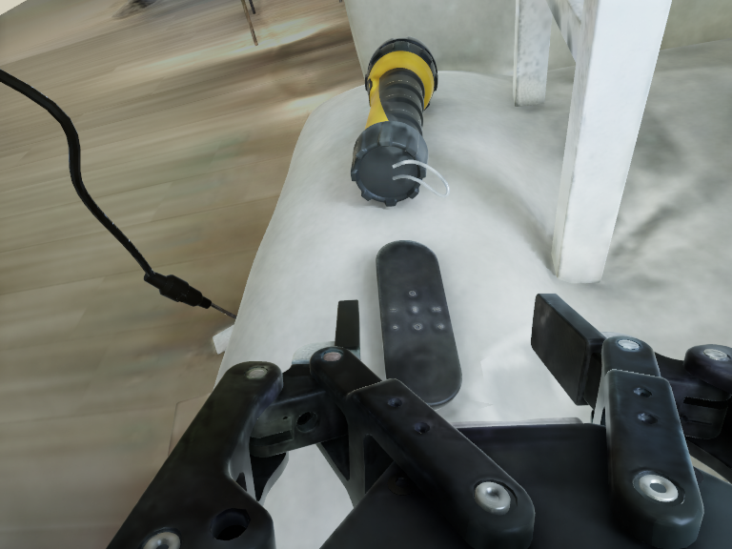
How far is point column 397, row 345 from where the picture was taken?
About 23.5 centimetres.

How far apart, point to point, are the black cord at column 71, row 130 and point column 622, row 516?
About 44.7 centimetres.

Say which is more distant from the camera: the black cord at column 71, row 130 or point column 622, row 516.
The black cord at column 71, row 130.

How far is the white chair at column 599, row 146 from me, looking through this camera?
About 24.6 centimetres.

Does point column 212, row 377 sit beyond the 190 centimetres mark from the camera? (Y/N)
N.

